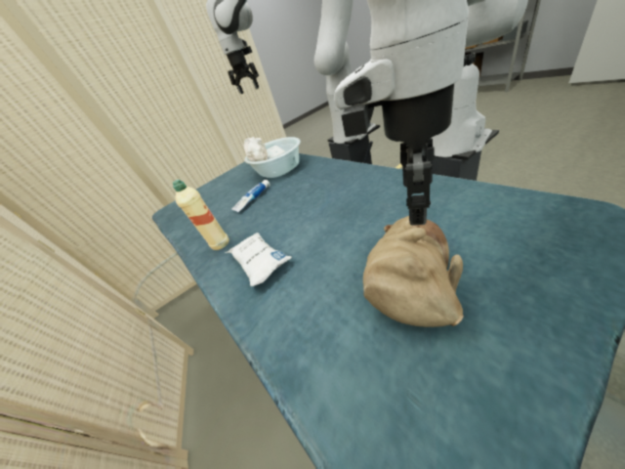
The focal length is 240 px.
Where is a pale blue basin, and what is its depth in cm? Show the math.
Position in the image: (277, 162)
Edge pixels: (256, 171), (300, 141)
Span in pixels = √((300 - 256)² + (171 - 141)²) = 53 px
Real span ≈ 23.2 cm
Depth = focal length · real span / span in pixels = 240 · 23.2 / 53 = 105.1 cm
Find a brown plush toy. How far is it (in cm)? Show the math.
Position in the image: (420, 255)
Edge pixels: (364, 271), (461, 271)
Span in pixels = 461 - 364 = 97 px
Real span ≈ 15.9 cm
Depth = focal length · real span / span in pixels = 240 · 15.9 / 97 = 39.3 cm
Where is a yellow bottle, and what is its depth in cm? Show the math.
Position in the image: (204, 215)
Edge pixels: (182, 190), (221, 248)
Span in pixels = √((221 - 182)² + (248 - 190)²) = 70 px
Real span ≈ 20.2 cm
Depth = focal length · real span / span in pixels = 240 · 20.2 / 70 = 69.3 cm
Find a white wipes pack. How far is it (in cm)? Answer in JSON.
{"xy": [259, 270], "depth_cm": 57.1}
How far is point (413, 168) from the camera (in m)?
0.259
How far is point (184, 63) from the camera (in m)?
1.351
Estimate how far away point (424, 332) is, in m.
0.391
